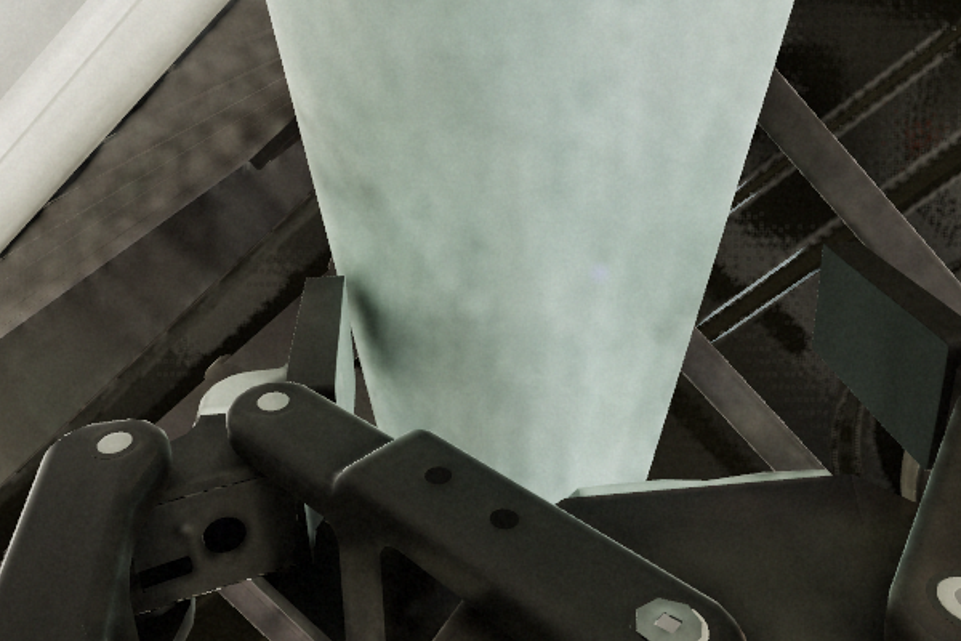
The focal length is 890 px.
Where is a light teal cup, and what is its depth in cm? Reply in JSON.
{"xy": [579, 239], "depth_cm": 12.9}
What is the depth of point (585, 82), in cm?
11.4
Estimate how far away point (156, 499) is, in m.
0.102
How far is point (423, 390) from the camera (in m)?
0.155
